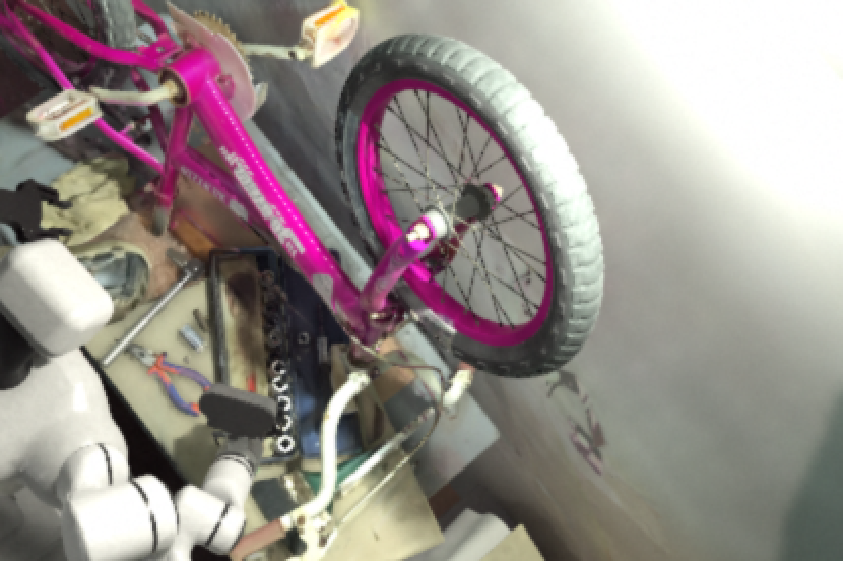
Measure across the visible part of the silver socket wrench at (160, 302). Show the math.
Physical span ≈ 22.3 cm
Opposite edges: (99, 364), (202, 262)
Span in pixels = sqrt((202 - 99)^2 + (364 - 262)^2) = 145 px
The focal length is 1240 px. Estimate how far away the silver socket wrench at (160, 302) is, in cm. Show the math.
Distance from the camera = focal length * physical span / span in pixels = 1240 * 22.3 / 145 = 190.7 cm
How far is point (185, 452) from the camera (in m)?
1.89
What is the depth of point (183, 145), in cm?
175.2
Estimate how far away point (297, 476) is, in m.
1.89
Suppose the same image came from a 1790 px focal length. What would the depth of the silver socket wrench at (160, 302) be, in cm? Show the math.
Distance from the camera = focal length * physical span / span in pixels = 1790 * 22.3 / 145 = 275.3 cm
